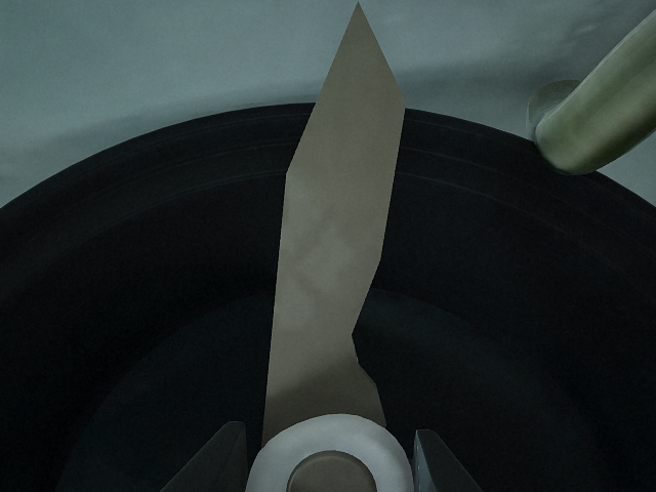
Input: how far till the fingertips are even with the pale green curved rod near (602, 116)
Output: 28 mm
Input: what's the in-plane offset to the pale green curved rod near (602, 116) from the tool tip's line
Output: right by 47 mm, then up by 52 mm
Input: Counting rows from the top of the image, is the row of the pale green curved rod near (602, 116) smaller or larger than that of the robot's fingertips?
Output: smaller
